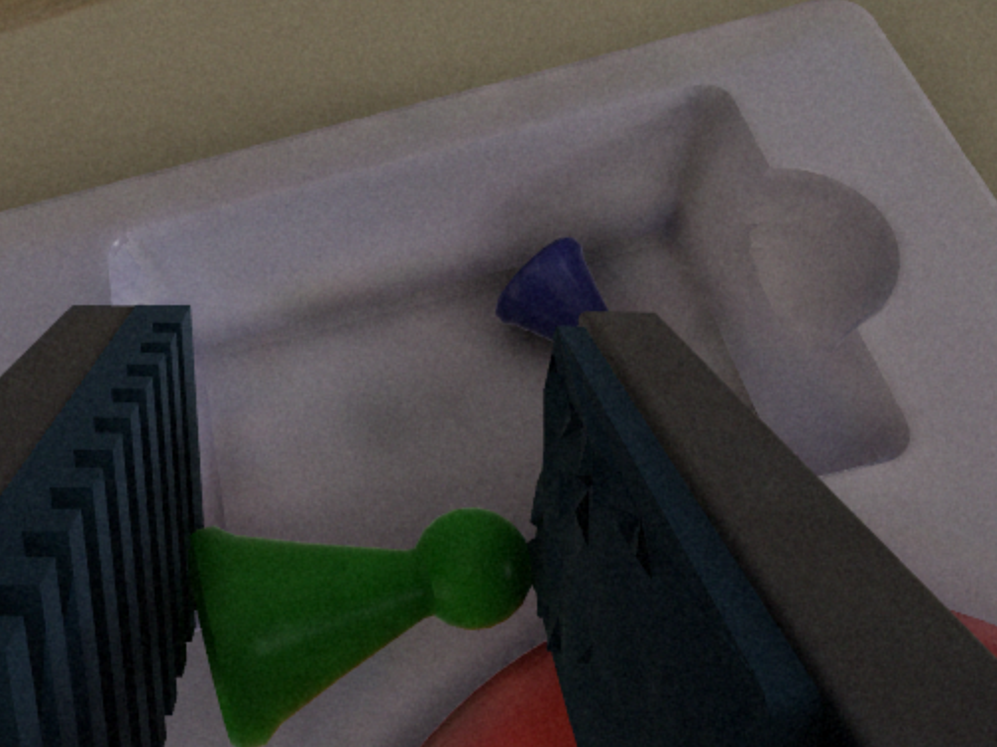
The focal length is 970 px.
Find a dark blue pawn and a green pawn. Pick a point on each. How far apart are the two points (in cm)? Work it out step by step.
Dark blue pawn: pixel (550, 288), depth: about 14.5 cm
Green pawn: pixel (284, 617), depth: about 6.9 cm
Difference across the image: about 4.6 cm
Depth difference = 14.5 - 6.9 = 7.6 cm
Total distance = sqrt(difference across the image^2 + depth difference^2) = sqrt(4.6^2 + 7.6^2) = 8.9 cm
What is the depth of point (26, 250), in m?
0.146
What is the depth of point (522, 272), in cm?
14.5
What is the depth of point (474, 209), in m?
0.153
